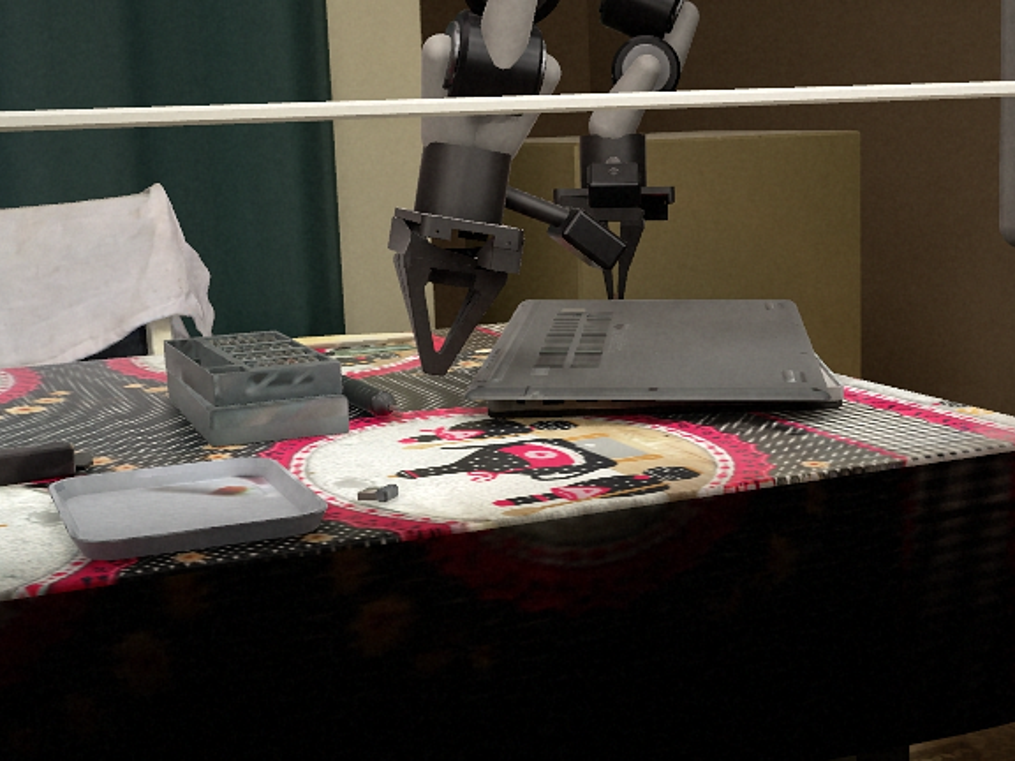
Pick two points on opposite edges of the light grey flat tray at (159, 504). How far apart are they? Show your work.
Physical size ≈ 12.5 cm
Edge pixels: (63, 521), (315, 492)
Size in pixels = √((315 - 63)² + (521 - 492)²) = 254 px
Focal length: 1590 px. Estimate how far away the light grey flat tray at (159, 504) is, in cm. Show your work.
Distance = focal length · physical size / size in pixels = 1590 · 12.5 / 254 = 78.2 cm
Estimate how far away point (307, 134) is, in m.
2.48
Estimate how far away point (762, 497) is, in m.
0.86
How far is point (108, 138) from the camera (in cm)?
235.5
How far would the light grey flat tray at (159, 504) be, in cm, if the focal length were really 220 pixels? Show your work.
Distance = focal length · physical size / size in pixels = 220 · 12.5 / 254 = 10.8 cm
